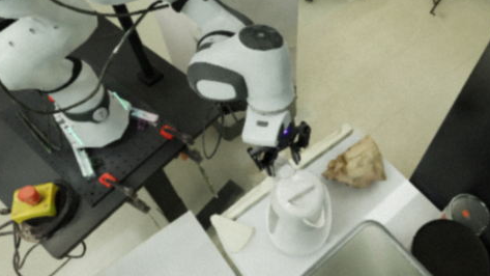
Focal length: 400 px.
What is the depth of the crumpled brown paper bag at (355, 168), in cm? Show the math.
Physical span ≈ 11.0 cm
Edges: (343, 152), (368, 186)
Apparent span = √((368 − 343)² + (186 − 152)²) = 42 px
Distance = focal length × physical span / apparent span = 400 × 11.0 / 42 = 104.8 cm
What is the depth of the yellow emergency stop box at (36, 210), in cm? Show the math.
Physical span ≈ 10.0 cm
Edges: (36, 185), (36, 225)
Apparent span = 225 − 185 = 40 px
Distance = focal length × physical span / apparent span = 400 × 10.0 / 40 = 100.0 cm
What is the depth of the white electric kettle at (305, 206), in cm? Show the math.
Physical span ≈ 13.5 cm
Edges: (268, 202), (330, 209)
Apparent span = √((330 − 268)² + (209 − 202)²) = 62 px
Distance = focal length × physical span / apparent span = 400 × 13.5 / 62 = 87.1 cm
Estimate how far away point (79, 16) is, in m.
0.85
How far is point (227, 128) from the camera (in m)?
2.03
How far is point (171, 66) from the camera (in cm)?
132.3
